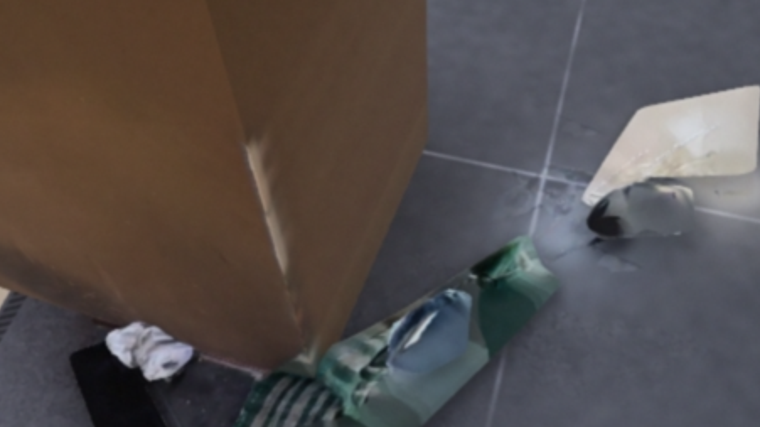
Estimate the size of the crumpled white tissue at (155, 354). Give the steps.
True size ≈ 5.6 cm
Edges: (113, 331), (178, 367)
Size in the image = √((178 − 113)² + (367 − 331)²) = 74 px
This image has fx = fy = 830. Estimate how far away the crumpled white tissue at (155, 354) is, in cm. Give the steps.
Depth = focal length × true size / size in the image = 830 × 5.6 / 74 = 62.8 cm
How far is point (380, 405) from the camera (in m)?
0.588
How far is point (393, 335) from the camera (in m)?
0.612
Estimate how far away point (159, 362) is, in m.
0.619
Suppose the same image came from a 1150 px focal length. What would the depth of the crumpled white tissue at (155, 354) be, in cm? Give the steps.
Depth = focal length × true size / size in the image = 1150 × 5.6 / 74 = 87.0 cm
